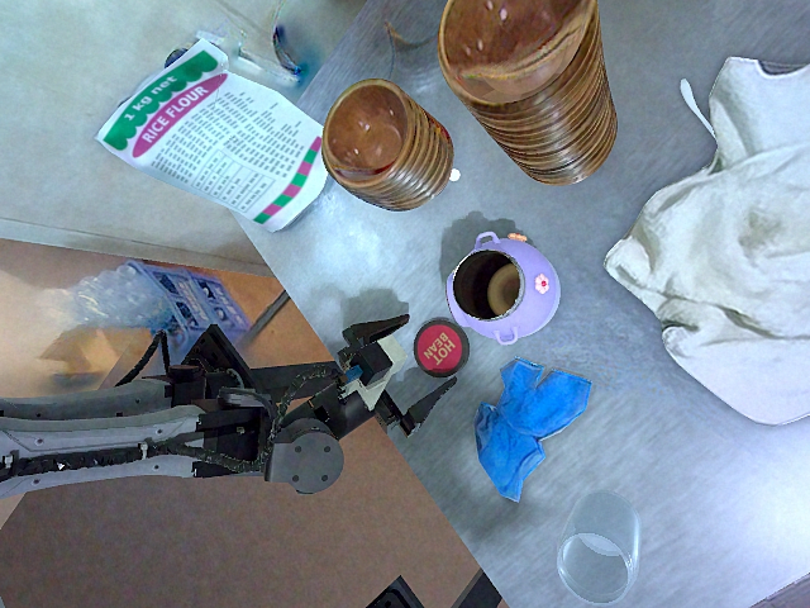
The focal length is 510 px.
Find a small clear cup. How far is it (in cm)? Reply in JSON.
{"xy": [604, 523], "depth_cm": 45.8}
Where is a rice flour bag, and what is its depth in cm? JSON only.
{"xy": [215, 113], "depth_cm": 61.7}
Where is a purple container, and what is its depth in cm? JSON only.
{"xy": [505, 274], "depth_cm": 60.6}
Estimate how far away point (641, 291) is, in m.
0.53
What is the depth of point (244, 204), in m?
0.70
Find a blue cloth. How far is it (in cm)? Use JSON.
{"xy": [539, 416], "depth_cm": 57.7}
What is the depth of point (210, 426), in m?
0.50
